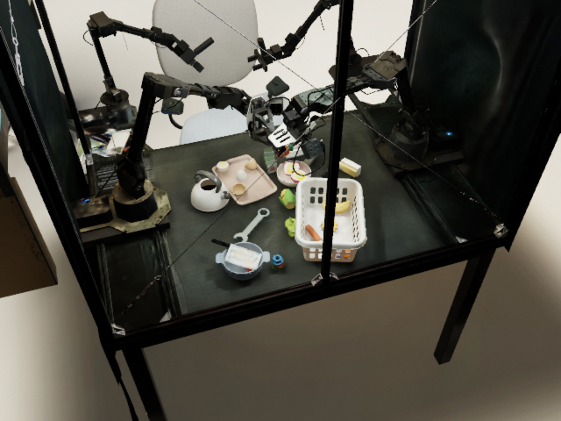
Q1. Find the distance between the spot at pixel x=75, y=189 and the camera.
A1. 6 ft

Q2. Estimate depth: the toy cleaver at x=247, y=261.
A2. 5 ft

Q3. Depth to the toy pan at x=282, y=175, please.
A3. 6 ft

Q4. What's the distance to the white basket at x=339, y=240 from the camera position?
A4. 6 ft

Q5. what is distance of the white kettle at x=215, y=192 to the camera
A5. 6 ft

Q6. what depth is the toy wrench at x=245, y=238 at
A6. 6 ft

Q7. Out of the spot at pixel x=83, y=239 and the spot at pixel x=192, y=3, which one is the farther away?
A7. the spot at pixel x=192, y=3

